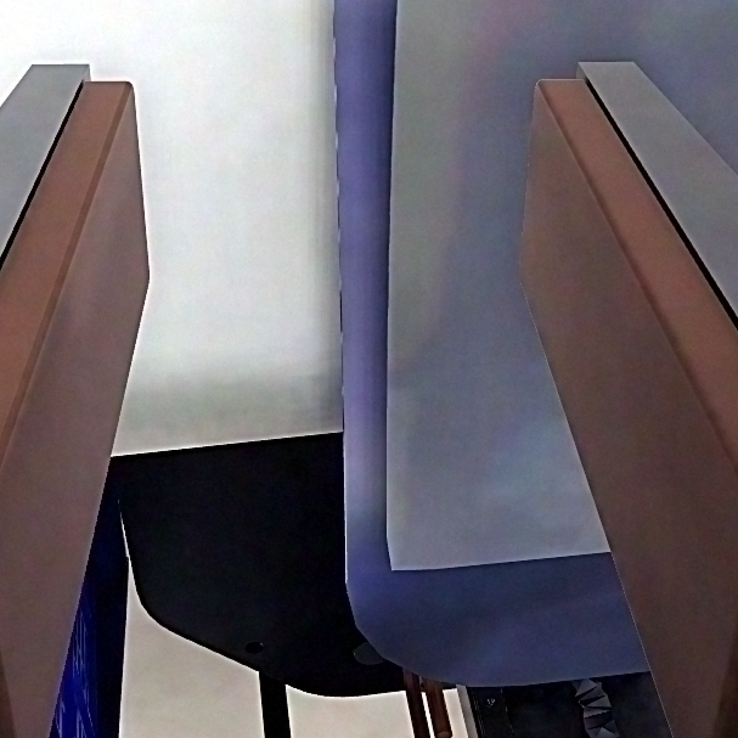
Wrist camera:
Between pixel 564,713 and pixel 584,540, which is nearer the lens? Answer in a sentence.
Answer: In the comparison between pixel 584,540 and pixel 564,713, the closer to the camera is pixel 584,540.
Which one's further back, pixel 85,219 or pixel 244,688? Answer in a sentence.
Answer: Between pixel 85,219 and pixel 244,688, the greater distance from the camera belongs to pixel 244,688.
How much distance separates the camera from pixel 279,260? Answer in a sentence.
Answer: Pixel 279,260 has a depth from the camera of 13.4 centimetres.
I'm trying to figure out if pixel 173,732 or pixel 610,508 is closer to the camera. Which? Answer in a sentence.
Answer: Weighing pixel 173,732 against pixel 610,508 for camera distance, the nearer is pixel 610,508.
